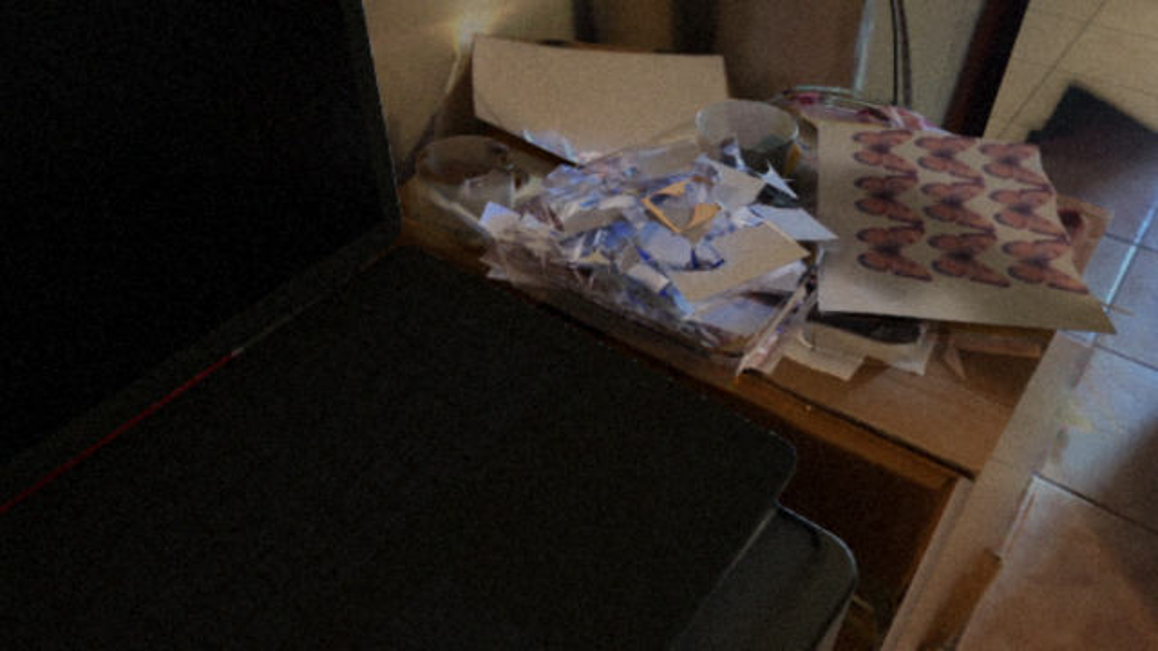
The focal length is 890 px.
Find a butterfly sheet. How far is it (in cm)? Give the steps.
Location: (932, 235)
Edges: (817, 214), (1068, 235)
Size in the image = sqrt((1068 - 817)^2 + (235 - 214)^2) = 252 px
Real size: about 15.9 cm
Depth = focal length * real size / size in the image = 890 * 15.9 / 252 = 56.2 cm
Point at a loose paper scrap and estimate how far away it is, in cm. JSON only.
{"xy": [570, 225], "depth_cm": 55.9}
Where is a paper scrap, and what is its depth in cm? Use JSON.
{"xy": [755, 246], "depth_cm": 51.8}
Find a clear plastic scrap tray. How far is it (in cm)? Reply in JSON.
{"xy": [654, 339], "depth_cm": 52.7}
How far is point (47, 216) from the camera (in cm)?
33.3
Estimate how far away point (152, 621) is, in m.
0.332
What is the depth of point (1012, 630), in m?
1.346
